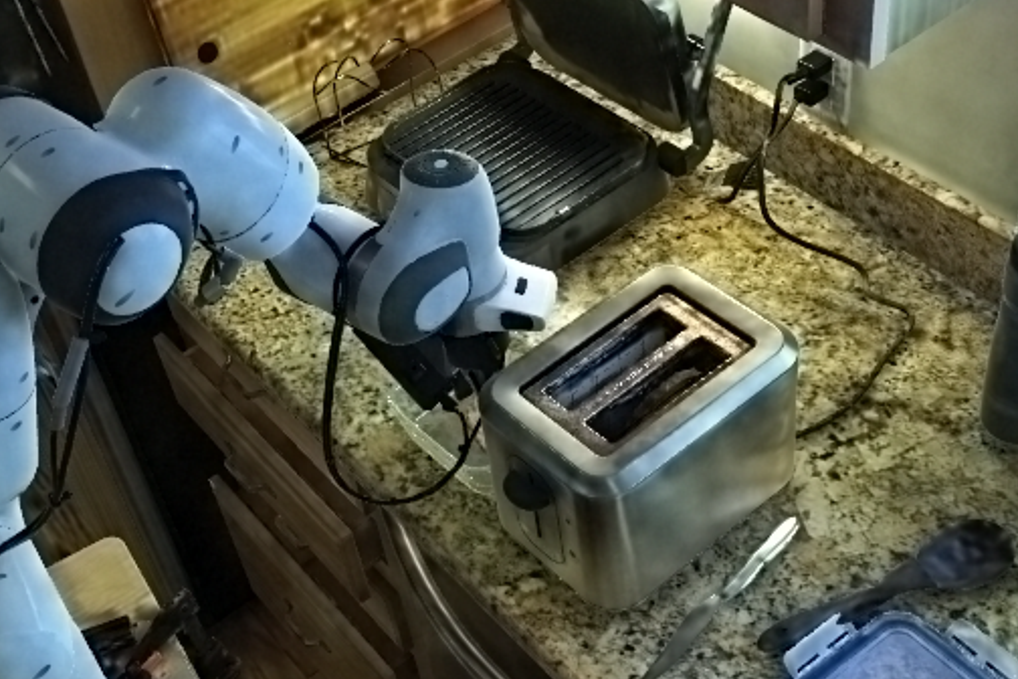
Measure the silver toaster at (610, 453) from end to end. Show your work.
Real size ≈ 32.0 cm
Endpoints: (509, 535), (777, 321)
Size in pixels = √((777 - 509)² + (535 - 321)²) = 343 px
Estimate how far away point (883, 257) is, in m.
1.67
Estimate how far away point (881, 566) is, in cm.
139.3
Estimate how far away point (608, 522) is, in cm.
128.9
